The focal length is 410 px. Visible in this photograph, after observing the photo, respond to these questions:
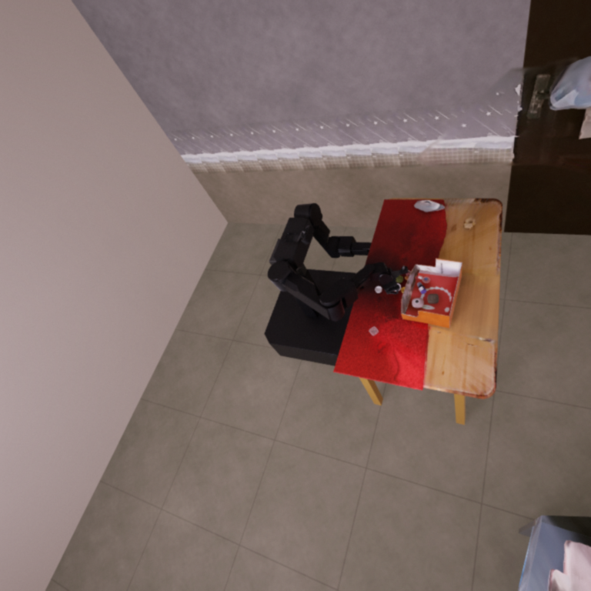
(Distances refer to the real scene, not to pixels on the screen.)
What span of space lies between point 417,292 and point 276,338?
106.0 cm

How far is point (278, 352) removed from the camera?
280.7cm

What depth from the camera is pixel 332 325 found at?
8.525ft

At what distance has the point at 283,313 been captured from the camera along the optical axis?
9.111 ft

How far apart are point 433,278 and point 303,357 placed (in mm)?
1090

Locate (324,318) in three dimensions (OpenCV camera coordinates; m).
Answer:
(0.188, 0.153, 2.645)

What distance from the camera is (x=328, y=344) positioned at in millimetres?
2537

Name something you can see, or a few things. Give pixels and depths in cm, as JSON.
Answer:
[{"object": "orange cardboard box", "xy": [447, 265], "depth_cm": 190.7}]

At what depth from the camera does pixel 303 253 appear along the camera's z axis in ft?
6.86

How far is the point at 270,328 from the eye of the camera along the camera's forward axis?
2750mm

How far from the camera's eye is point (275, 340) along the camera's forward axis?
8.812 feet

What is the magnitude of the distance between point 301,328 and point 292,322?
0.09m

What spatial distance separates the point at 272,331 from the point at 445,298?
1.21 metres

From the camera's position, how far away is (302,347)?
2.59 m

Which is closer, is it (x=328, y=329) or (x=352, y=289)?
(x=352, y=289)

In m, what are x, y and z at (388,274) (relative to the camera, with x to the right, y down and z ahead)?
(0.426, -0.097, 1.863)

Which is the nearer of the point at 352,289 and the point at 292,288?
the point at 352,289

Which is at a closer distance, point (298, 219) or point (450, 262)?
point (450, 262)
